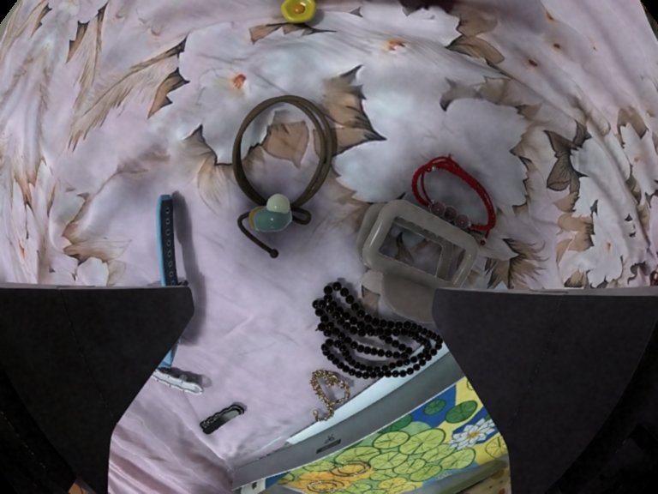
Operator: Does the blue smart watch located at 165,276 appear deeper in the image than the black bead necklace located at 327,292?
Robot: Nope.
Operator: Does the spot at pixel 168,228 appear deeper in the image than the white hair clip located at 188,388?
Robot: Nope.
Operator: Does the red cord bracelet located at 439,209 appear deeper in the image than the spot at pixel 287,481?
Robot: Nope.
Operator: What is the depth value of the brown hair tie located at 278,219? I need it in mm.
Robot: 128 millimetres.
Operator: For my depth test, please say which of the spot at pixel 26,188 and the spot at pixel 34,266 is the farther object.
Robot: The spot at pixel 34,266.
